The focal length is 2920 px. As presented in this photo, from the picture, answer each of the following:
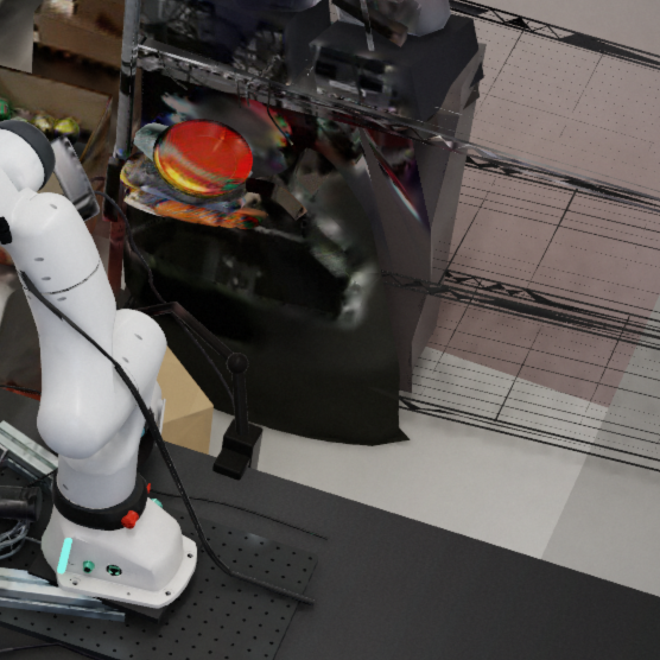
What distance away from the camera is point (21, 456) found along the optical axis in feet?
14.250

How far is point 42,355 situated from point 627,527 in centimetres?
178.5

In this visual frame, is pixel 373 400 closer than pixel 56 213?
No

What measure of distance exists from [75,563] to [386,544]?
49.2 centimetres

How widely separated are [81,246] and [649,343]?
2.170 meters

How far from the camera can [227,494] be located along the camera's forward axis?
4.403 metres

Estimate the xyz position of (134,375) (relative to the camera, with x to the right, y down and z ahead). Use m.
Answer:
(-0.265, 0.062, 3.969)

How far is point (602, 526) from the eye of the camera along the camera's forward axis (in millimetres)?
5406

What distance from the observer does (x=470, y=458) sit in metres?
5.497

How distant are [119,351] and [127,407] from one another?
7.8cm

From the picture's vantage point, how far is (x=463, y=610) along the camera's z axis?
428.6 centimetres

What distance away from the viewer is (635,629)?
4295 mm

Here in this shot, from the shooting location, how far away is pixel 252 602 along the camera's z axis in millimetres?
4238

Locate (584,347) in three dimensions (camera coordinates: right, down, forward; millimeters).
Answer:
(501, 34, 5750)

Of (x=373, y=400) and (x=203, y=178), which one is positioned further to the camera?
(x=373, y=400)

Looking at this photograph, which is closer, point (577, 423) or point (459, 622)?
point (459, 622)

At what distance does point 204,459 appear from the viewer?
445.0 centimetres
